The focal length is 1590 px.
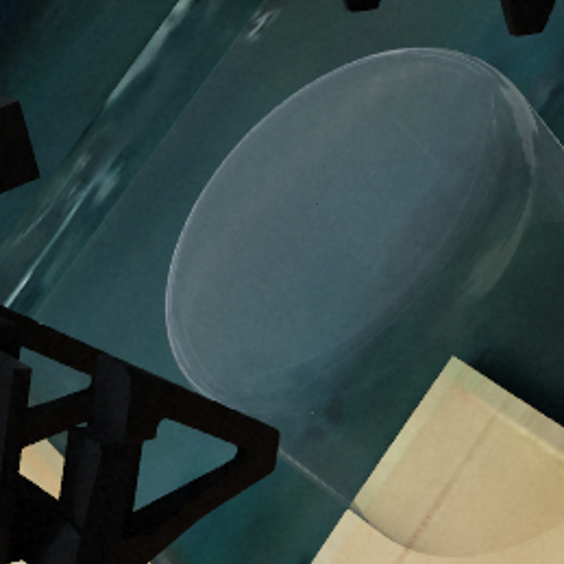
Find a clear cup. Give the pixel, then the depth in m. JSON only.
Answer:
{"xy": [351, 234], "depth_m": 0.550}

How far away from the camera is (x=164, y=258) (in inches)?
32.88

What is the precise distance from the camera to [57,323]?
86.6 centimetres

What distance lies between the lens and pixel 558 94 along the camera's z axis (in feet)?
2.342

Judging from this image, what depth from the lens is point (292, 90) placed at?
0.832 meters

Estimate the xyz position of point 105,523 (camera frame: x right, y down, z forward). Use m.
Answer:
(-0.051, 0.070, 0.457)

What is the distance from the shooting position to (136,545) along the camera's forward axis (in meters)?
0.467

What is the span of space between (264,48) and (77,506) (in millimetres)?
449

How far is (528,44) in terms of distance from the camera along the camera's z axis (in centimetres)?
74.0

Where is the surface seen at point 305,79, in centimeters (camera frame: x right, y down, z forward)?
(1.3, -10.5, 83.0)

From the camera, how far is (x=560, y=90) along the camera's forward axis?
714 mm

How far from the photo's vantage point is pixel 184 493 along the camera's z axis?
493mm
